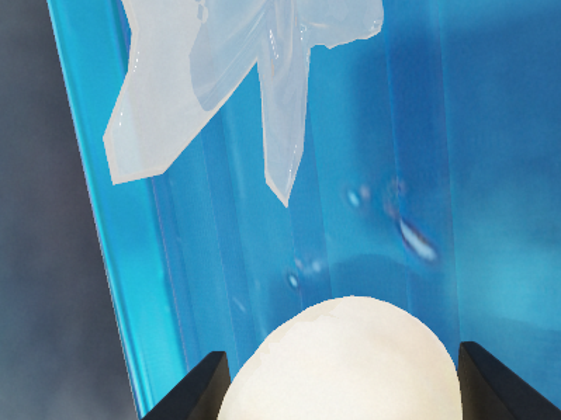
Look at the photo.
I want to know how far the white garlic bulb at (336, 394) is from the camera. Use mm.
89
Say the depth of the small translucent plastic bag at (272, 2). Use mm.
152
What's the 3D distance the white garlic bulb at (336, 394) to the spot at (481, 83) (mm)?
65
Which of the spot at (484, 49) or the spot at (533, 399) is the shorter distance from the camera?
spot at (533, 399)
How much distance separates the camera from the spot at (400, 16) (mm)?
123
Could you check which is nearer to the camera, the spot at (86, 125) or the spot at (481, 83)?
spot at (481, 83)
